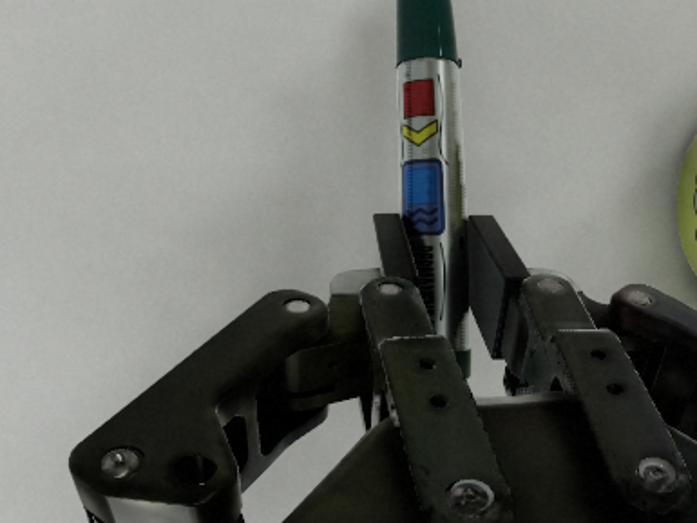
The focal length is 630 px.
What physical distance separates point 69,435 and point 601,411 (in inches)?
7.71

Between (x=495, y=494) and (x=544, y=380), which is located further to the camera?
(x=544, y=380)

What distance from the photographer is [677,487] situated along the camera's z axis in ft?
0.231

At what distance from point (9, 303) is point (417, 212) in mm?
155

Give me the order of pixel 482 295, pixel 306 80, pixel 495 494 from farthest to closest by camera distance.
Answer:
1. pixel 306 80
2. pixel 482 295
3. pixel 495 494

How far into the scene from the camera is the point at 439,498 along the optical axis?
7.1cm

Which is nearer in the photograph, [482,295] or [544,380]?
[544,380]

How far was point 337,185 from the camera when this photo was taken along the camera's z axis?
0.706 feet

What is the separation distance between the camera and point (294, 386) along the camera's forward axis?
0.388 ft

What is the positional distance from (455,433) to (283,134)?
0.152 m

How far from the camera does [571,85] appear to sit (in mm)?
218

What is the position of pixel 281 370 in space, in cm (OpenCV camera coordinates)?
(-1.2, 2.0, 11.7)

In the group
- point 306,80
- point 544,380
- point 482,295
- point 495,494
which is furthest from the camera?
point 306,80

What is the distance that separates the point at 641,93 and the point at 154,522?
22.2 cm

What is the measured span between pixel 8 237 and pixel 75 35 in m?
0.079

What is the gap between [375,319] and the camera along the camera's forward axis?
11.4 cm

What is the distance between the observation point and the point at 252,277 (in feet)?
0.706

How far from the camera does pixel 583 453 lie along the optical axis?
0.085 metres

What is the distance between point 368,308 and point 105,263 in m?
0.131

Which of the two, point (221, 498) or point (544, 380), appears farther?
point (544, 380)

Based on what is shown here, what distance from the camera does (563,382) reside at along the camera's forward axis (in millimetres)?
97

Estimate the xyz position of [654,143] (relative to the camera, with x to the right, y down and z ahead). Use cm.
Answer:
(11.8, -4.3, 22.0)

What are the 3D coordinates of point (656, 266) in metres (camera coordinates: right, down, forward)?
(0.118, 0.003, 0.223)
